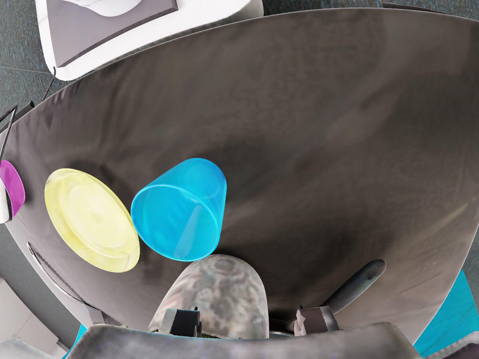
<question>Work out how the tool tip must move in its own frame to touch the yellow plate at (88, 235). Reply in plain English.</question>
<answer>In the gripper's frame, the offset from the fingertips to the yellow plate at (88, 235) is 25.0 cm to the left, 8.0 cm down and 21.7 cm forward.</answer>
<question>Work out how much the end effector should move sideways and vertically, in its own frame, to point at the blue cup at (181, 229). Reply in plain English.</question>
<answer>To line the gripper up with the blue cup at (181, 229) in its own frame, it should move 6.1 cm to the left and 1.5 cm down.</answer>
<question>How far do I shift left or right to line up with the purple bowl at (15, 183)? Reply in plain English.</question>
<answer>To be in line with the purple bowl at (15, 183), the fingertips should slide 39.9 cm to the left.</answer>
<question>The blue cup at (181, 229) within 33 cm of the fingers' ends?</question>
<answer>yes</answer>
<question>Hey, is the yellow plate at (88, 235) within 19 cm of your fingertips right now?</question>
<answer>no</answer>
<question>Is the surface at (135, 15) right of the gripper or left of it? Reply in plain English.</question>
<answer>The side of the gripper that the surface at (135, 15) is on is the left.</answer>
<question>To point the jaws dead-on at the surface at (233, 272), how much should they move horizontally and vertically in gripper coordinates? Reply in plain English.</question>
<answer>In the tool frame, pointing the fingers straight at the surface at (233, 272) calls for a shift of 1.1 cm to the left and 7.2 cm down.</answer>
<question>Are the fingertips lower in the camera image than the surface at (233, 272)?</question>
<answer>Yes.</answer>
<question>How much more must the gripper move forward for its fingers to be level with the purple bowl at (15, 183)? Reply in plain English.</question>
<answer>Along where the gripper points, the separation between its tips and the purple bowl at (15, 183) is 20.2 cm.</answer>
